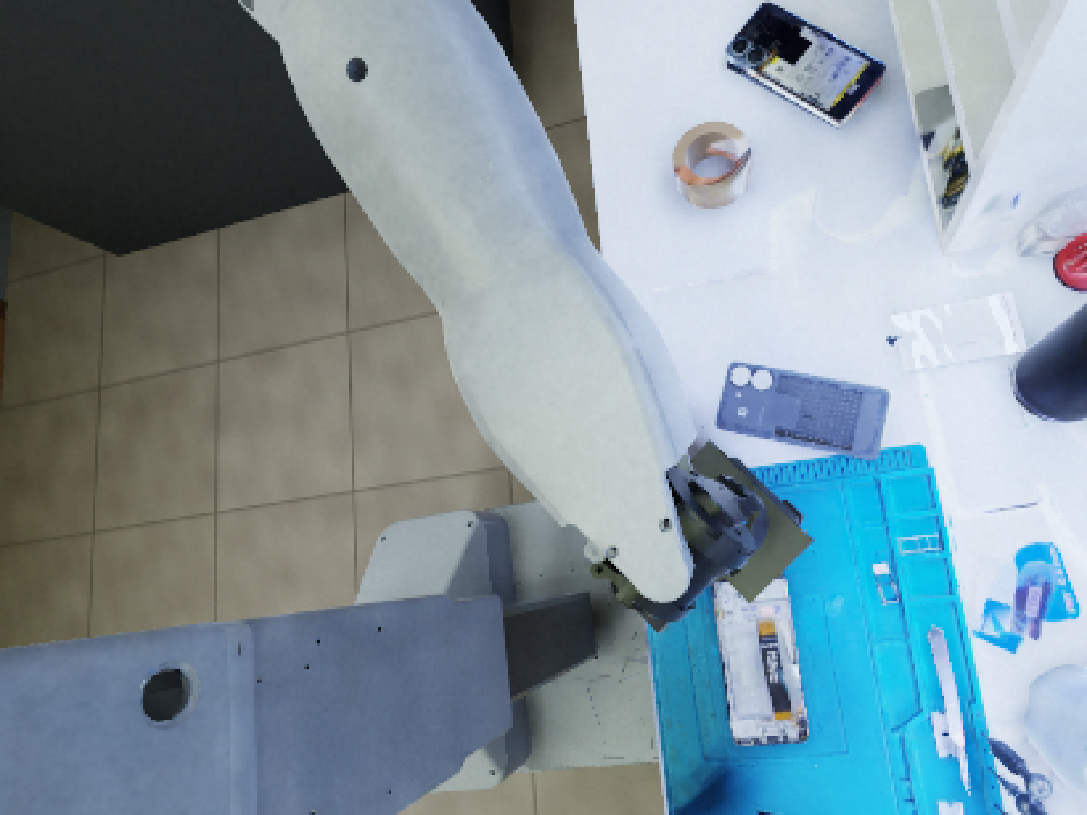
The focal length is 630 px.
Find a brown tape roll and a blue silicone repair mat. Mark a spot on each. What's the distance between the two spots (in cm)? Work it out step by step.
Brown tape roll: at (691, 152), depth ≈ 69.2 cm
Blue silicone repair mat: at (889, 723), depth ≈ 58.3 cm
Offset in the image plane ≈ 60.6 cm
Depth offset = 69.2 - 58.3 = 10.9 cm
Total distance = sqrt(offset in the image plane^2 + depth offset^2) = sqrt(60.6^2 + 10.9^2) = 61.6 cm
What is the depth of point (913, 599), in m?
0.59
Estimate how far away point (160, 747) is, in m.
0.30
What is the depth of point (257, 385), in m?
1.76
